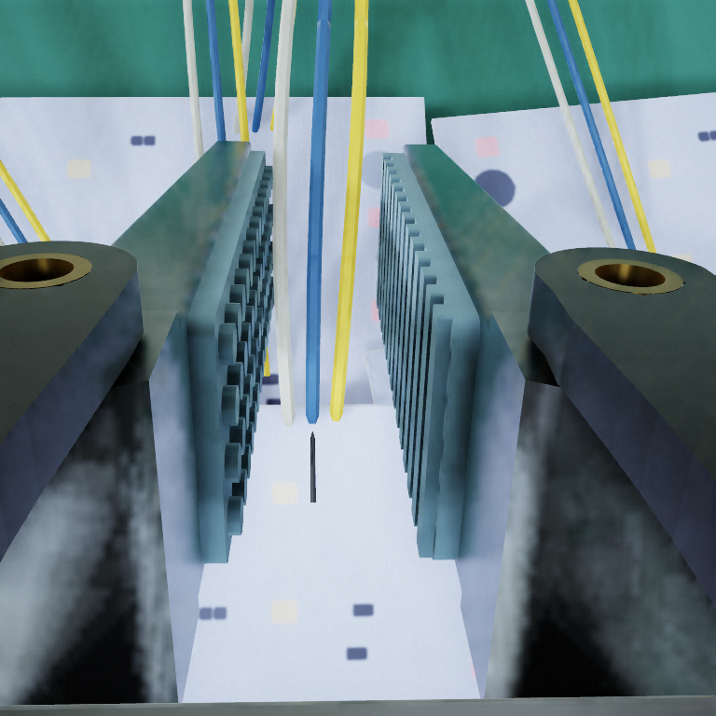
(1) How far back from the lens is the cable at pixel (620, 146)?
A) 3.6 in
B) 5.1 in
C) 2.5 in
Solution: B)
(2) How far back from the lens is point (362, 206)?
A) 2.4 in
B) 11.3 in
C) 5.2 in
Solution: C)
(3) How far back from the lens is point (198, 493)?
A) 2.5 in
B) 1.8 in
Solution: A)
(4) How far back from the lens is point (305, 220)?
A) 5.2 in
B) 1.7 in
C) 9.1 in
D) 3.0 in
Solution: A)
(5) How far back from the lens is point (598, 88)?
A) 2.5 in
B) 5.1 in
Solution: B)
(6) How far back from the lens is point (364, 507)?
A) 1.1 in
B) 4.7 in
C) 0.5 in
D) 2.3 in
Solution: B)
